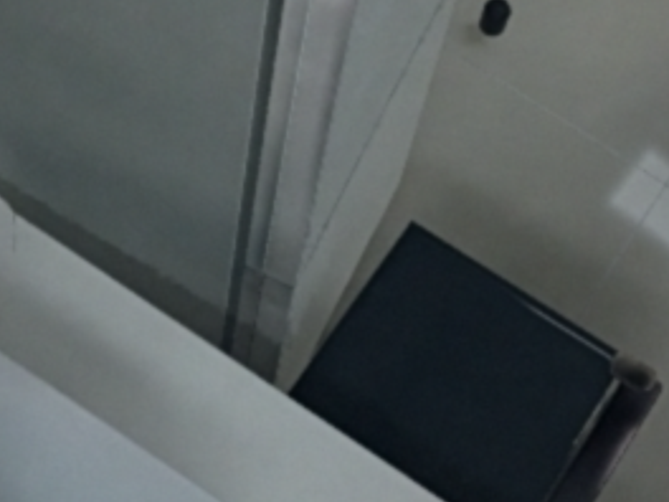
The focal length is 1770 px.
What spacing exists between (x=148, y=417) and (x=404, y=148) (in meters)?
0.806

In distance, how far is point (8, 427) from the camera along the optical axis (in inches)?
57.15

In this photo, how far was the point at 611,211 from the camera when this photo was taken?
2.710m

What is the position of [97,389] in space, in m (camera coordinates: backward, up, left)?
(-1.745, -0.135, 0.233)

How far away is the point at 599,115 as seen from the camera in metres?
2.776

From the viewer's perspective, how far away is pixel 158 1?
1.481 m

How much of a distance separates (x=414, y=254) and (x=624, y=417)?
0.303 m

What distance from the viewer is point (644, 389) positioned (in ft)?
6.621

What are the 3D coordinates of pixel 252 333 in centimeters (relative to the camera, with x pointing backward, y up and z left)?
(-200.6, -9.3, 9.3)

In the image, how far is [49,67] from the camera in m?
1.668

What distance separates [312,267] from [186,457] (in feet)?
1.040

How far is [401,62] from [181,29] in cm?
45.5

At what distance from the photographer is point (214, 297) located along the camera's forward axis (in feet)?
6.448

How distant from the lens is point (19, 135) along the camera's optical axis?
1.827m

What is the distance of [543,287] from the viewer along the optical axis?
264.7 centimetres

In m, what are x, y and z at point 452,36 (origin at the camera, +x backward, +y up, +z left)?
(-2.807, 0.340, -0.187)
